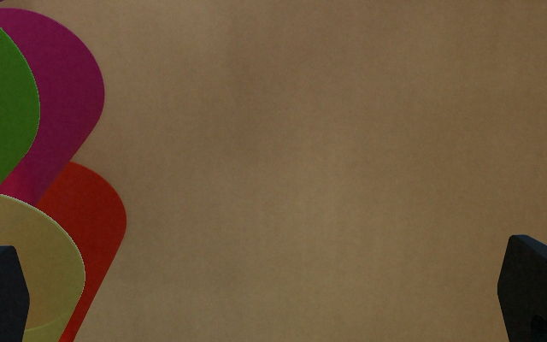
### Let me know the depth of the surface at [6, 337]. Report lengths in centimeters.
10.9 cm.

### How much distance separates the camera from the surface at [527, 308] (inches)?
4.2 in.

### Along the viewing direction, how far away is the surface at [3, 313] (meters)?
0.108 m.

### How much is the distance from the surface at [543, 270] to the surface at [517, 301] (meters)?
0.013 m.

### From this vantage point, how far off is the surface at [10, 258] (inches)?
4.4 in.

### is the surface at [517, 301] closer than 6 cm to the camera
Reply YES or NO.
NO.

